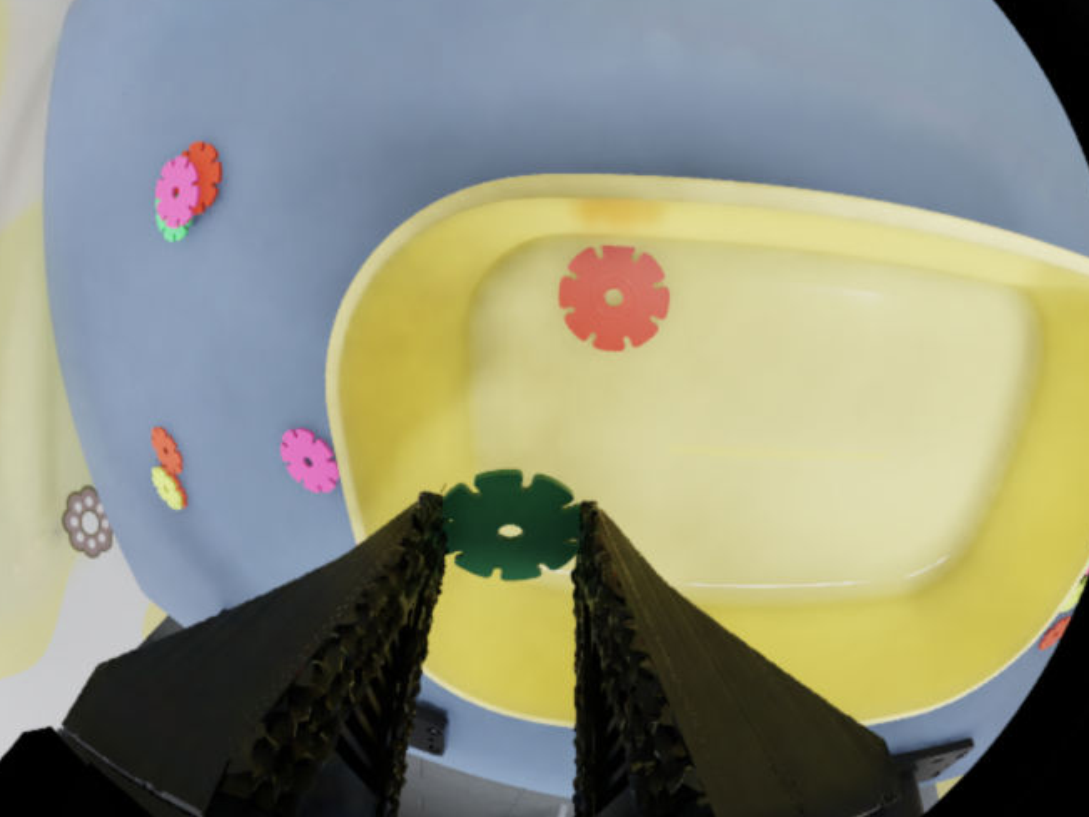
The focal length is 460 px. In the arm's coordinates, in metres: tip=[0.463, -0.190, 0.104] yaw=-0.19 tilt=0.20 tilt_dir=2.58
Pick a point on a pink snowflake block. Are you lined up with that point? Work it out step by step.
Pink snowflake block: pixel (179, 218)
Spot straight below the gripper: (559, 407)
Error right in the image ~ -0.174 m
Error up in the image ~ 0.062 m
Image right, in the arm's axes = (cos(yaw), sin(yaw)) = (cos(-0.19), sin(-0.19)) = (0.982, -0.189)
Image up, in the arm's axes = (-sin(yaw), cos(yaw)) = (0.189, 0.982)
Move = error right * image right + error up * image up = -0.174 * (0.982, -0.189) + 0.062 * (0.189, 0.982) = (-0.159, 0.094) m
New position = tip + move = (0.463, -0.190) + (-0.159, 0.094) = (0.304, -0.096) m
Distance to move = sqrt((-0.159)**2 + 0.094**2) = 0.185 m
Lined up (within 0.02 m)? 0.185 >= 0.02, so no
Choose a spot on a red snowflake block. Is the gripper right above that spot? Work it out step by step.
Red snowflake block: pixel (209, 154)
Spot straight below the gripper: (559, 407)
Error right in the image ~ -0.157 m
Error up in the image ~ 0.089 m
Image right, in the arm's axes = (cos(yaw), sin(yaw)) = (cos(-0.19), sin(-0.19)) = (0.982, -0.189)
Image up, in the arm's axes = (-sin(yaw), cos(yaw)) = (0.189, 0.982)
Move = error right * image right + error up * image up = -0.157 * (0.982, -0.189) + 0.089 * (0.189, 0.982) = (-0.137, 0.117) m
New position = tip + move = (0.463, -0.190) + (-0.137, 0.117) = (0.326, -0.073) m
Distance to move = sqrt((-0.137)**2 + 0.117**2) = 0.180 m
Lined up (within 0.02 m)? 0.180 >= 0.02, so no
